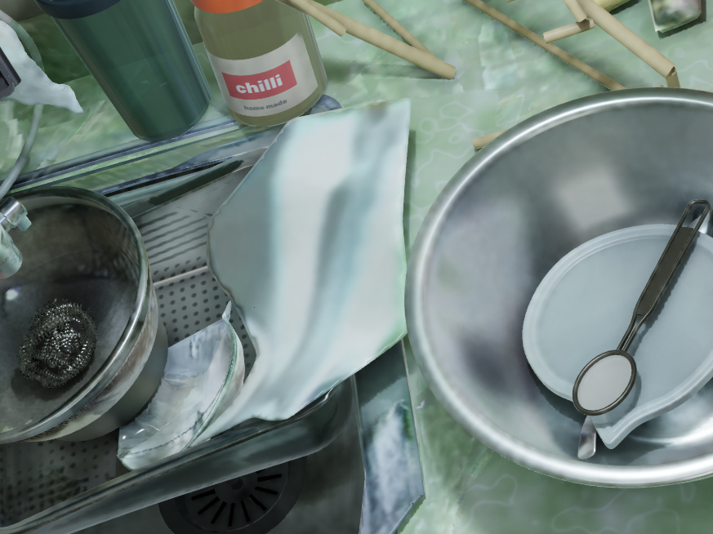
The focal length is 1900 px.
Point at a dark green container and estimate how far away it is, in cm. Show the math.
Position in the image: (144, 77)
Edge pixels: (100, 87), (184, 28)
Apparent size = √((184 - 100)² + (87 - 28)²) = 103 px
Real size ≈ 6.8 cm
Depth = focal length × real size / apparent size = 1900 × 6.8 / 103 = 125.4 cm
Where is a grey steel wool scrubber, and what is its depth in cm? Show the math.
Position in the image: (51, 348)
Edge pixels: (42, 385), (75, 303)
Apparent size = √((75 - 42)² + (385 - 303)²) = 88 px
Real size ≈ 5.8 cm
Depth = focal length × real size / apparent size = 1900 × 5.8 / 88 = 125.2 cm
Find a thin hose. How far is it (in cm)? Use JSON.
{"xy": [19, 165], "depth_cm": 130.6}
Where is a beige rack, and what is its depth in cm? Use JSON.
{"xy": [647, 50], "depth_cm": 113.6}
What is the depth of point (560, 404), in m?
1.10
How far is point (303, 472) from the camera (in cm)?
132.0
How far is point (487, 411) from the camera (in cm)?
104.7
